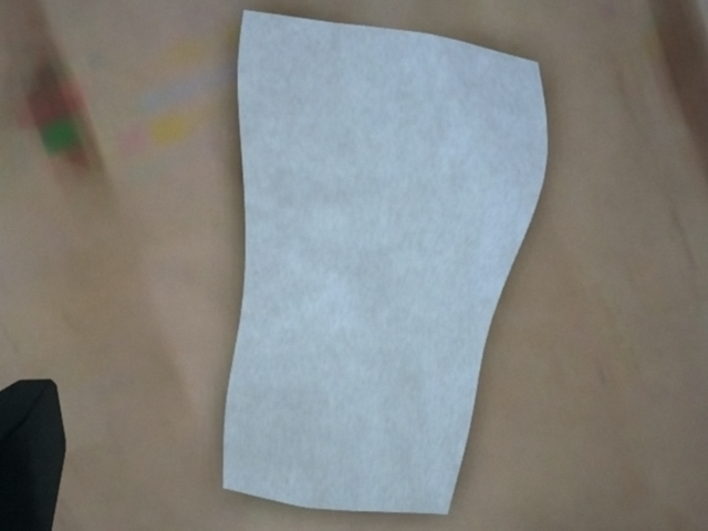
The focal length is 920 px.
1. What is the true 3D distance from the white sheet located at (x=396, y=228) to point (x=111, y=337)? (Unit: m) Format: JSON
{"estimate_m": 0.067}
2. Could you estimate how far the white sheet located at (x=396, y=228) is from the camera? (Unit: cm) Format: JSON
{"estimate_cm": 19.7}
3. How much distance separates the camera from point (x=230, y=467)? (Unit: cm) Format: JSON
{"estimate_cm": 19.2}
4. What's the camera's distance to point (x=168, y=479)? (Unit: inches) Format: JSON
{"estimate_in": 8.0}
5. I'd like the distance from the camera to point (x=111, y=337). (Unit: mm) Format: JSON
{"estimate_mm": 200}
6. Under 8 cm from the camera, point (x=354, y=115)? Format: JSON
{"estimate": false}
